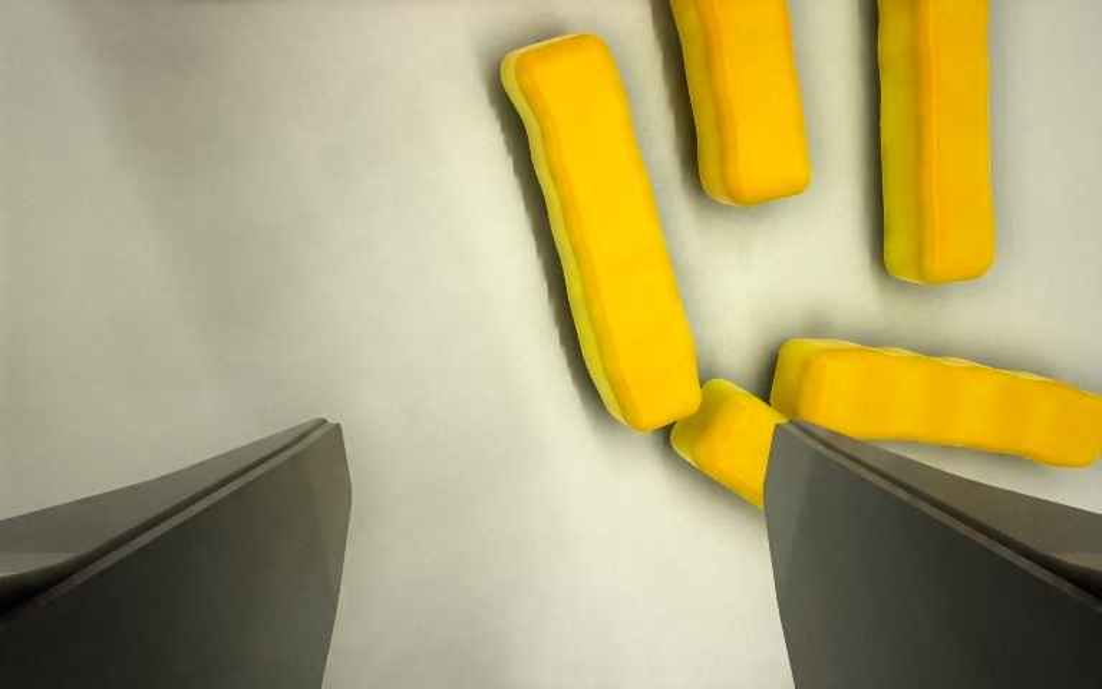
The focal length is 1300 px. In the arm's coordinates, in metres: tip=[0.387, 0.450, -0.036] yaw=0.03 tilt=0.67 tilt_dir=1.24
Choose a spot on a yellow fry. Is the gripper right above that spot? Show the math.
Yellow fry: at (916, 96)
Where the gripper would land: (459, 362)
Offset right in the image ≈ 0.061 m
Offset up in the image ≈ 0.036 m
Image right, in the arm's axes = (cos(yaw), sin(yaw)) = (cos(0.03), sin(0.03)) = (1.000, 0.030)
Image up, in the arm's axes = (-sin(yaw), cos(yaw)) = (-0.030, 1.000)
Move = offset right · image right + offset up · image up = 0.061 · (1.000, 0.030) + 0.036 · (-0.030, 1.000) = (0.060, 0.038) m
Goal = tip + move = (0.387, 0.450) + (0.060, 0.038) = (0.447, 0.488) m
Distance to move = √(0.060² + 0.038²) = 0.071 m
Lined up (within 0.02 m)? 0.071 ≥ 0.02, so no
